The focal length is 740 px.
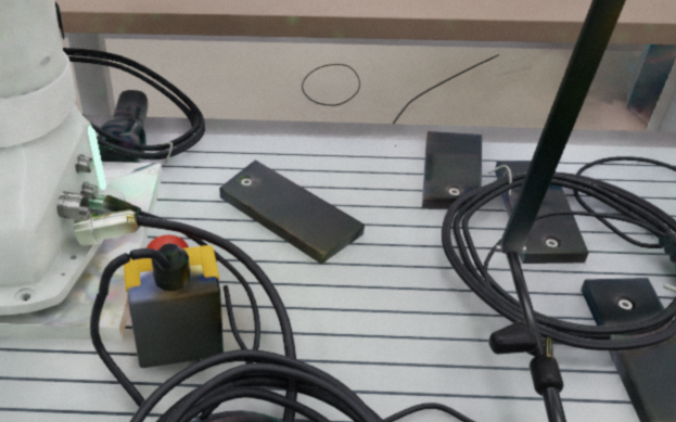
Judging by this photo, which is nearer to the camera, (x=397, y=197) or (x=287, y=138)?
(x=397, y=197)

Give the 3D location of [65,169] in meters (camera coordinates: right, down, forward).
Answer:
(-0.232, -0.036, 0.616)

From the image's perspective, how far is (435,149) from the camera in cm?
83.2

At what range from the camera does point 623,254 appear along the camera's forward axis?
735mm

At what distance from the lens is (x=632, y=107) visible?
2.38m

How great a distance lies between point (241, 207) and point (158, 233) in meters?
0.09

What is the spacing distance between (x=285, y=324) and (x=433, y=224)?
0.24 m

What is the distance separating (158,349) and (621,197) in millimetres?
491

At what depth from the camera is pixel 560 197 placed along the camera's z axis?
777 mm

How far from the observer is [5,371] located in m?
0.57

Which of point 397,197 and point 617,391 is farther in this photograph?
point 397,197

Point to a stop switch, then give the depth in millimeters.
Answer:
(168, 333), 559 millimeters

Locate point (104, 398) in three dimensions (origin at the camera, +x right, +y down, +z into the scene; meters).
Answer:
(-0.181, 0.146, 0.554)

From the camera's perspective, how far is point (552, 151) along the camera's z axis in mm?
550

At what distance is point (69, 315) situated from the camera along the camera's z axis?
0.60 m

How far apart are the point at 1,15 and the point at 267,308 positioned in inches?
12.41

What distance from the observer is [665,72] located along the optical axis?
223.7 centimetres

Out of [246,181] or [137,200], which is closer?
[137,200]
